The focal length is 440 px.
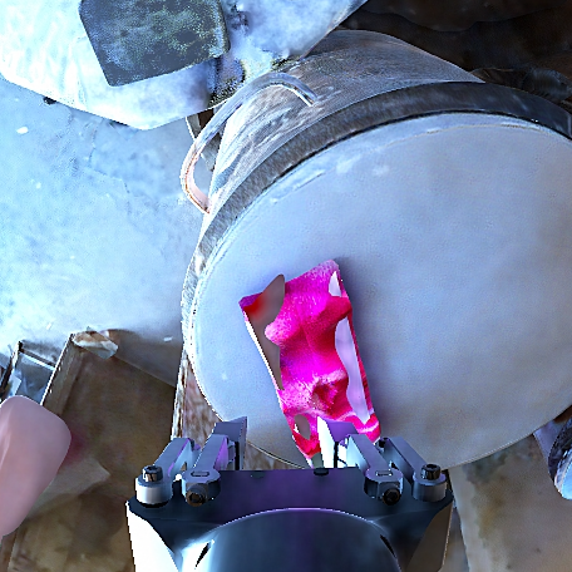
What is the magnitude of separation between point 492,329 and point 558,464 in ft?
1.11

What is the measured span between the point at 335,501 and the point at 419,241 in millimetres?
189

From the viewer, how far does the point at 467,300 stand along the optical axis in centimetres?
29.3

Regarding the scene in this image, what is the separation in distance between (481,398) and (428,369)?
0.246ft

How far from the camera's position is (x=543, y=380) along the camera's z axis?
0.35 metres

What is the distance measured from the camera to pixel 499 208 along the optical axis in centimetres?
25.1

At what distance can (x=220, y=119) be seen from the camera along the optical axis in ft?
1.05

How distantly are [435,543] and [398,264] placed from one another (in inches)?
7.63

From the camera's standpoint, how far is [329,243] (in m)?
0.27

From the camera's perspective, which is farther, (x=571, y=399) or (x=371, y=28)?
(x=371, y=28)

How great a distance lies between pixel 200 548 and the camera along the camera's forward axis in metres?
0.09

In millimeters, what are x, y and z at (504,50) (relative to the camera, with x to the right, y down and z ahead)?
(549, -591, 916)

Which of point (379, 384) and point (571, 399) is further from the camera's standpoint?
point (571, 399)

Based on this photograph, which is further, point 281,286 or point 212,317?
point 212,317

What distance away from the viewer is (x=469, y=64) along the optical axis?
939mm

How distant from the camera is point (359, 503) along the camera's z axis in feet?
0.36

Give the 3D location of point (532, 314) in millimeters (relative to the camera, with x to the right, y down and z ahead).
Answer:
(187, 17, 302)
